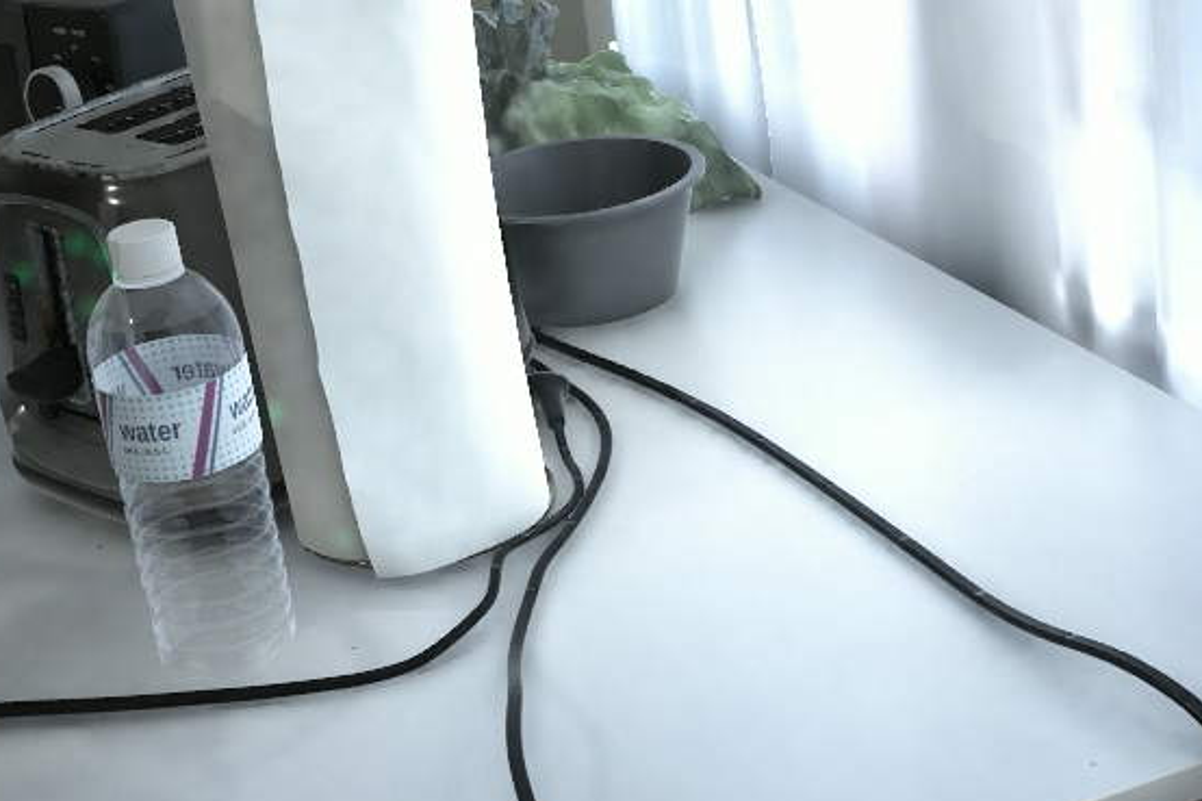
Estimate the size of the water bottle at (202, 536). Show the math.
Real size ≈ 17.3 cm
Endpoints: (151, 282), (231, 679)
Size in pixels = √((231 − 151)² + (679 − 282)²) = 405 px
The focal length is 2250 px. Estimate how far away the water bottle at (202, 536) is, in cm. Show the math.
Depth = focal length × real size ÷ size in pixels = 2250 × 17.3 ÷ 405 = 96.1 cm
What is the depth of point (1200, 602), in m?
0.907
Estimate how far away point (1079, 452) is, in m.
1.043
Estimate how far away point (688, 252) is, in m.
1.356
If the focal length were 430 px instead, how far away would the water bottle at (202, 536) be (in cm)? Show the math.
Depth = focal length × real size ÷ size in pixels = 430 × 17.3 ÷ 405 = 18.4 cm
